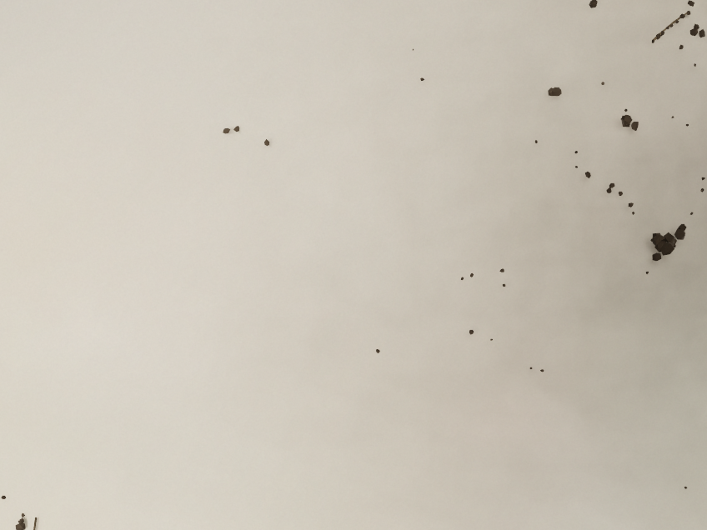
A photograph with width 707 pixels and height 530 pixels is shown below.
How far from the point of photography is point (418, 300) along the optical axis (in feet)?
0.78

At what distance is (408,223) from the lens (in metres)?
0.24

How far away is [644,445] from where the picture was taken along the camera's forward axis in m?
0.22

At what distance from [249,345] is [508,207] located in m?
0.07

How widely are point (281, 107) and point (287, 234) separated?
1.31 inches

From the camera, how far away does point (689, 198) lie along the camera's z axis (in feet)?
0.81

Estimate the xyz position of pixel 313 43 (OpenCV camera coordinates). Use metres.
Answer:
(-0.010, -0.054, 0.266)

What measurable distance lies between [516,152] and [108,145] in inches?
3.72

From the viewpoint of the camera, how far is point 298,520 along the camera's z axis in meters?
0.22

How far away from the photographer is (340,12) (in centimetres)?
26.9

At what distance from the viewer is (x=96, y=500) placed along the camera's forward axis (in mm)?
221

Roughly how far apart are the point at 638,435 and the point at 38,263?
13.5 centimetres

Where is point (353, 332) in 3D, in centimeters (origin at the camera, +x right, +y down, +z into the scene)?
(0.0, 1.5, 23.5)

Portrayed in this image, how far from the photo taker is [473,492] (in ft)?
0.72

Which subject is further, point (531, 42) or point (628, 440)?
point (531, 42)

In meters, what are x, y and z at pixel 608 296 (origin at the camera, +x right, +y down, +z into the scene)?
(0.056, 0.007, 0.237)

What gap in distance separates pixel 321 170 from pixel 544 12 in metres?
0.07

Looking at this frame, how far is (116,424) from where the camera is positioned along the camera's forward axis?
8.96 inches

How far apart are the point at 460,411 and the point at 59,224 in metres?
0.10

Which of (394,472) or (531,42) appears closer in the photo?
(394,472)

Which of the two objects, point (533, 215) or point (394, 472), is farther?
point (533, 215)
